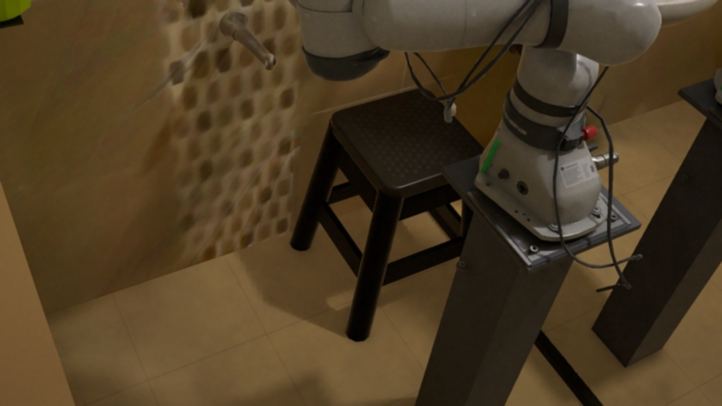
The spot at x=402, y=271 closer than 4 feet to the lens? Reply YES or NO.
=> NO
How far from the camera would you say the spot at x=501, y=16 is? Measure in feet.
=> 3.1 feet
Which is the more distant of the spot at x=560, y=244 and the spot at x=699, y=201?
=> the spot at x=699, y=201
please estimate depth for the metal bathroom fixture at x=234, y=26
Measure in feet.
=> 5.1 feet
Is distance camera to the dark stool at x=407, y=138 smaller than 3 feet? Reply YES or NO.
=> NO
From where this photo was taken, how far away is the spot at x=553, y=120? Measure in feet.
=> 3.6 feet
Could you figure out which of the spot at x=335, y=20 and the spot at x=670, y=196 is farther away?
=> the spot at x=670, y=196
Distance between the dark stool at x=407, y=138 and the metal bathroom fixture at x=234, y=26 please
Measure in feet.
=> 1.6 feet
